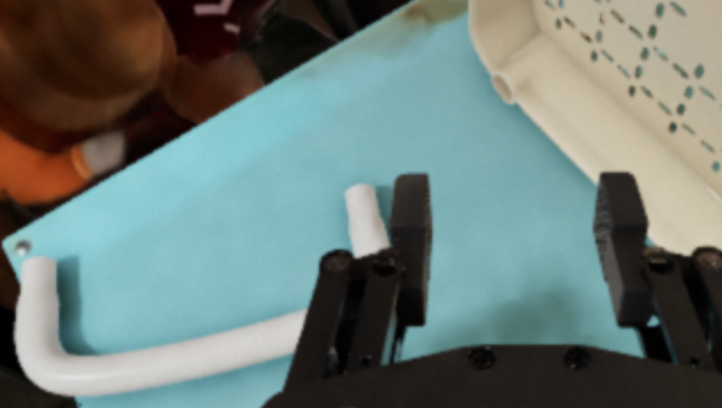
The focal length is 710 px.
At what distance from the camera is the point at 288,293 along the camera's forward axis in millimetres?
407

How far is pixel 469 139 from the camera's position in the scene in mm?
434

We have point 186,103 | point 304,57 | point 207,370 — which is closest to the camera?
point 207,370

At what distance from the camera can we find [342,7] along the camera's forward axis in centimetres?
82.6

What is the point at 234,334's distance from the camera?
14.98 inches

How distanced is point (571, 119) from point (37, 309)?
12.49 inches

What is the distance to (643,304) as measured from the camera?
137 millimetres

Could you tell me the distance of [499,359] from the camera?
119 millimetres

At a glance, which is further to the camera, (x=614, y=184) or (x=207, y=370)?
(x=207, y=370)

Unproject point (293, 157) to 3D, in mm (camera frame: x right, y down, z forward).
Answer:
(-41, -29, 446)

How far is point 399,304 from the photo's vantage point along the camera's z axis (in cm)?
14.6

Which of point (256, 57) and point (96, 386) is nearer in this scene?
point (96, 386)

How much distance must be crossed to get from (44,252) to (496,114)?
0.935ft

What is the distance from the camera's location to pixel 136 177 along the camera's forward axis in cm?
45.5

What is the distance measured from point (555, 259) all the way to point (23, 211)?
0.46 metres

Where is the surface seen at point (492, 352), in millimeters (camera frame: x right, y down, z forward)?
(23, 26, 121)

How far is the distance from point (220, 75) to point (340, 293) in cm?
53.5

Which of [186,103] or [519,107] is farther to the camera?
[186,103]

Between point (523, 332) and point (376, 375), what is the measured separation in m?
0.27

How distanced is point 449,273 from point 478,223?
0.116ft

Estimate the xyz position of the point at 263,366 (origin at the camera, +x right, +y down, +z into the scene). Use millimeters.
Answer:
(-52, 87, 390)

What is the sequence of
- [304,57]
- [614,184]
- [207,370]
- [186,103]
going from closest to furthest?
[614,184] < [207,370] < [186,103] < [304,57]

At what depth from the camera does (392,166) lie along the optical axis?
43.3cm
